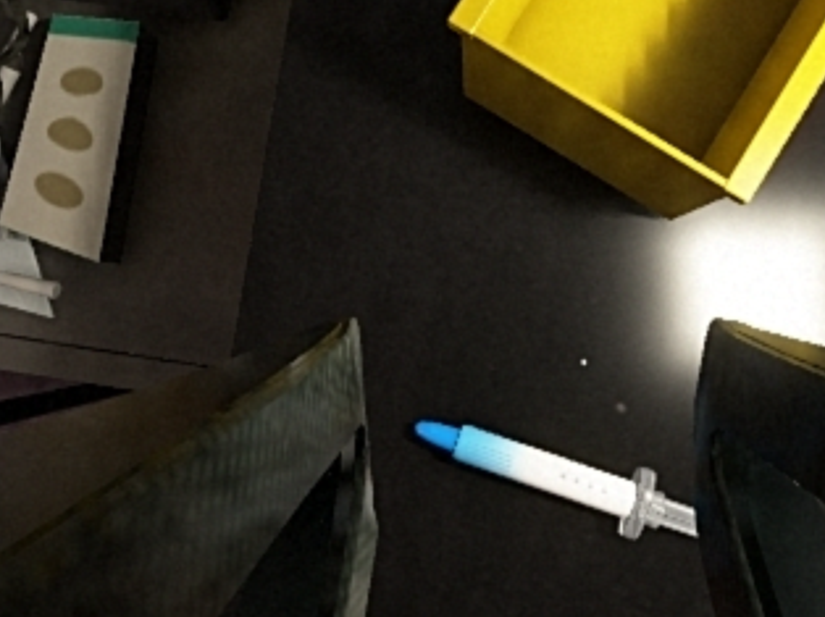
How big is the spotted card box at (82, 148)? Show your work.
Physical size: about 15.8 cm
Opposite edges: (58, 246), (114, 21)
Size in pixels = sqrt((114 - 58)^2 + (246 - 21)^2) = 232 px
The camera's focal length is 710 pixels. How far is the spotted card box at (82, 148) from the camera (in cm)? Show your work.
Depth = focal length * physical size / size in pixels = 710 * 15.8 / 232 = 48.4 cm
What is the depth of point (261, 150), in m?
0.514
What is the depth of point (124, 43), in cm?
48.8
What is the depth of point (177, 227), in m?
0.511
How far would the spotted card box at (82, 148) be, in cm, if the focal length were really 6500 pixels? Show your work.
Depth = focal length * physical size / size in pixels = 6500 * 15.8 / 232 = 442.7 cm
